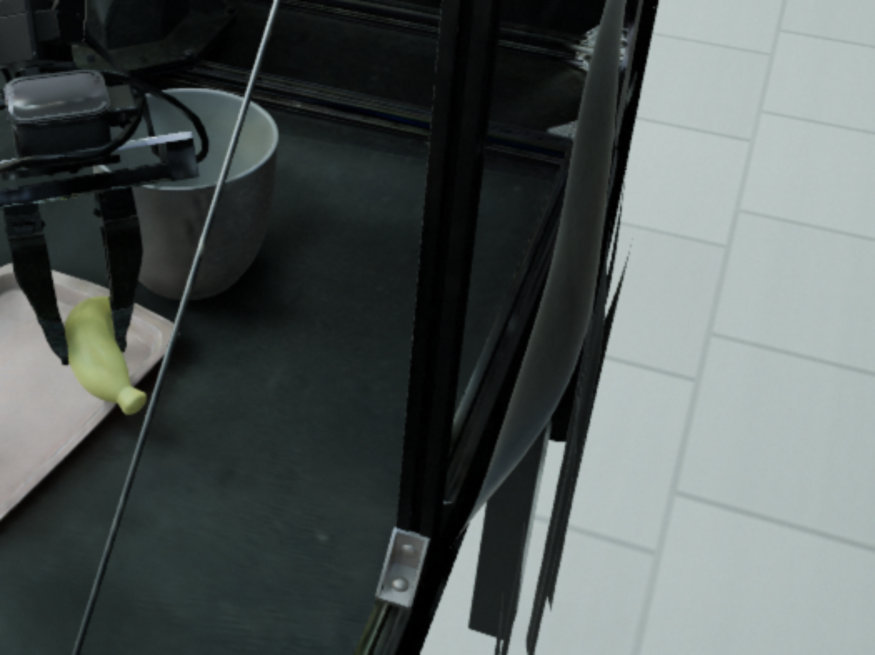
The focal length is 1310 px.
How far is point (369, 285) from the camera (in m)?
0.915
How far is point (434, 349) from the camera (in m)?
0.612
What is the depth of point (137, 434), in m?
0.805
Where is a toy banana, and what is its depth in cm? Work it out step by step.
Location: (90, 325)
Edges: (72, 371), (121, 352)
Size in pixels = sqrt((121 - 72)**2 + (371 - 352)**2) = 53 px
True size ~ 3.0 cm
Depth = focal length * true size / size in pixels = 1310 * 3.0 / 53 = 74.2 cm
